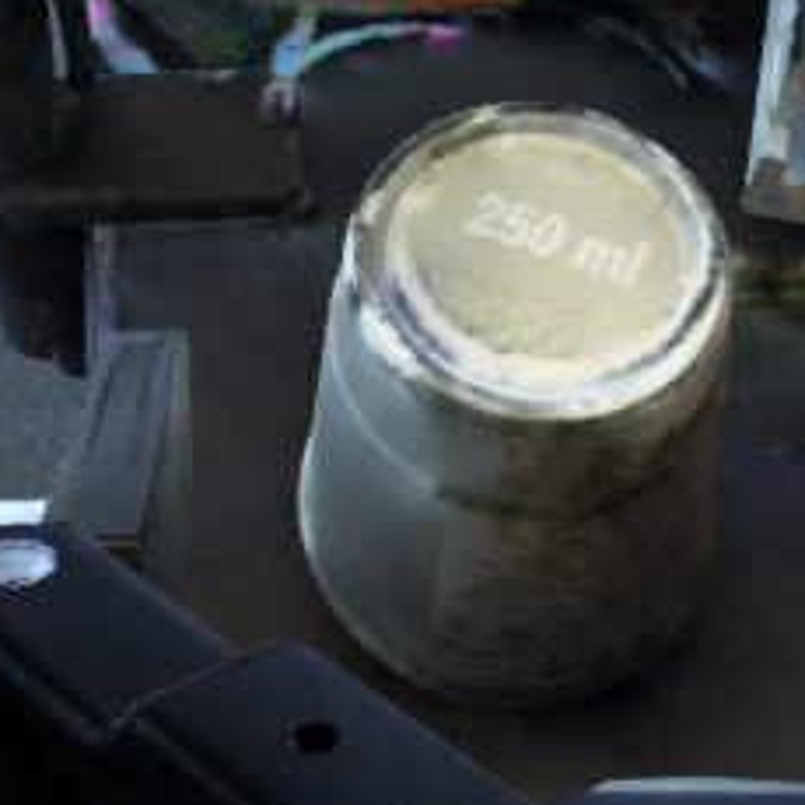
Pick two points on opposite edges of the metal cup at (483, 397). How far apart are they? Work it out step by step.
Actual size ~ 5.2 cm
Opposite edges: (322, 370), (720, 438)
Apparent size = sqrt((720 - 322)**2 + (438 - 370)**2) = 404 px
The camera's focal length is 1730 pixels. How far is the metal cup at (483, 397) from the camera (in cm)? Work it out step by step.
Depth = focal length * actual size / apparent size = 1730 * 5.2 / 404 = 22.3 cm
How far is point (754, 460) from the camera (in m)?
0.278
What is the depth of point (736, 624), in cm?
26.1
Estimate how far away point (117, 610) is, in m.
0.105
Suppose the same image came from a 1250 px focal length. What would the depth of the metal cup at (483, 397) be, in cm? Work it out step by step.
Depth = focal length * actual size / apparent size = 1250 * 5.2 / 404 = 16.1 cm
